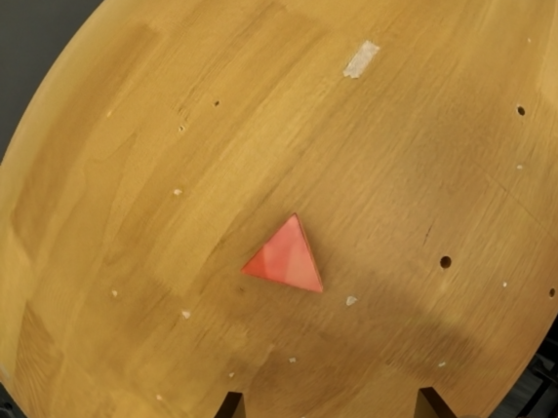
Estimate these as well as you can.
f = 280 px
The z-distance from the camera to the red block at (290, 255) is 153 mm.
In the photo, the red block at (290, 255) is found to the left of the gripper.
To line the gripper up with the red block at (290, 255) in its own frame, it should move 21 mm to the left and 75 mm up.
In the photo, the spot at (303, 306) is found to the left of the gripper.
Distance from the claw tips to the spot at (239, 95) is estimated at 210 mm.
